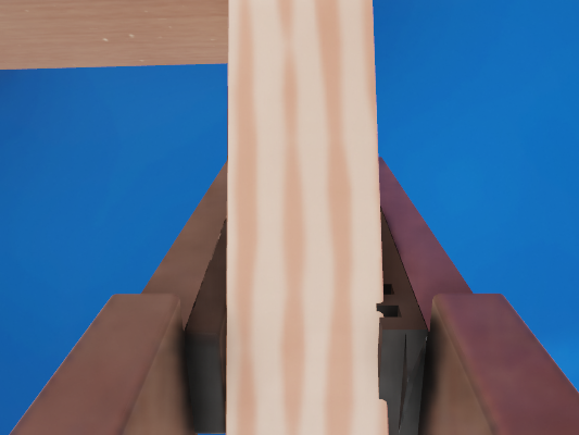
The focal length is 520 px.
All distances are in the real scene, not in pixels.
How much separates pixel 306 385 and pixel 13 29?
7.08 inches

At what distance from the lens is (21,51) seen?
7.65 inches

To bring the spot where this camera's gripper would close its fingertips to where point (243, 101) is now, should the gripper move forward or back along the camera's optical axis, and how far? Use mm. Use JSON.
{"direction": "back", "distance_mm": 45}

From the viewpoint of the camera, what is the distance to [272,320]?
0.049 m

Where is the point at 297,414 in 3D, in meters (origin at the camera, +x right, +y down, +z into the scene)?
(0.001, 0.018, 0.048)

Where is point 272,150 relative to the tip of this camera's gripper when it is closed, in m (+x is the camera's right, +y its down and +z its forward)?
(-0.005, -0.002, -0.046)

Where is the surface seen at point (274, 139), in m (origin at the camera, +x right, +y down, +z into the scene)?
(-0.002, -0.008, 0.052)

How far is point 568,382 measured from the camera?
3.3cm

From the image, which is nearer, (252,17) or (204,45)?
(252,17)

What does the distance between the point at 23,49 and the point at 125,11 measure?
0.052m

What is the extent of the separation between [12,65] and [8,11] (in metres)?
0.044

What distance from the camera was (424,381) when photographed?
4.7 cm

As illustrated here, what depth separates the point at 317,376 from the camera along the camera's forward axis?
4.9cm

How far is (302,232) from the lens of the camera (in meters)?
0.051

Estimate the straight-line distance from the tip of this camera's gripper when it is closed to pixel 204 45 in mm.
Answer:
115

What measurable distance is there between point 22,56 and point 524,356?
212 millimetres

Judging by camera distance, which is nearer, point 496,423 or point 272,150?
point 496,423

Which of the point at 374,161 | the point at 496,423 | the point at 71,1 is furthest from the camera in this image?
the point at 71,1

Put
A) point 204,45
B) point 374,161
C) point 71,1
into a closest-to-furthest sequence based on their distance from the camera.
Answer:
point 374,161, point 71,1, point 204,45

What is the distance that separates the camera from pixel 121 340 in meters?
0.038

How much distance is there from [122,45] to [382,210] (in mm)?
153

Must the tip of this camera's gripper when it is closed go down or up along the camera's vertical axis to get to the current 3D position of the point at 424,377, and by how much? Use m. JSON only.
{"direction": "down", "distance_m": 0.019}

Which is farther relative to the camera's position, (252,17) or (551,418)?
(252,17)

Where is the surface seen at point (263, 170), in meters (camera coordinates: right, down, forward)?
(-0.003, -0.005, 0.052)

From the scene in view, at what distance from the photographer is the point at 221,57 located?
0.201m

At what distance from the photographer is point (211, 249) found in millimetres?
60

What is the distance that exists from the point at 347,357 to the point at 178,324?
0.052 ft
